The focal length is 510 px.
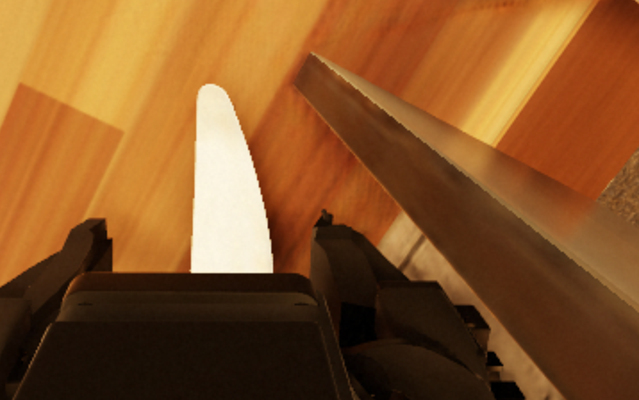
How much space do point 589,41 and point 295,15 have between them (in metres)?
0.07

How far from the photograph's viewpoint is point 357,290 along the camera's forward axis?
0.310 feet

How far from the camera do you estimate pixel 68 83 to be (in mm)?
116

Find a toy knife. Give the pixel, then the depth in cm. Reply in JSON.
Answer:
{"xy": [220, 197], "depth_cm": 13.2}

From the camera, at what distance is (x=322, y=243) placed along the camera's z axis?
0.11m

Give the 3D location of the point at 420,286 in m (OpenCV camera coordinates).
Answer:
(0.016, 0.014, 0.095)

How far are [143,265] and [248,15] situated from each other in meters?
0.08

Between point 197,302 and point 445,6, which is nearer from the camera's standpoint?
point 197,302

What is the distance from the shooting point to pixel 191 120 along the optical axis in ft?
0.41

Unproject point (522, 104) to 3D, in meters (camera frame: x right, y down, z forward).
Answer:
(0.051, -0.026, 0.142)

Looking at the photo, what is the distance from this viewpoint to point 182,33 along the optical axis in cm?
11.6

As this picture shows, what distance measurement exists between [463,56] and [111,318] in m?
0.11

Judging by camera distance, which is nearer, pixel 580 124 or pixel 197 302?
pixel 197 302

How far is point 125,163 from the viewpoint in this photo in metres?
0.13

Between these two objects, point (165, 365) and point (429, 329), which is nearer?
point (165, 365)

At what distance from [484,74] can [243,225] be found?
0.07 meters

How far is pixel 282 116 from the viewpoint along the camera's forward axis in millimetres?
131

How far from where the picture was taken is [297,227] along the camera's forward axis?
14.6 cm
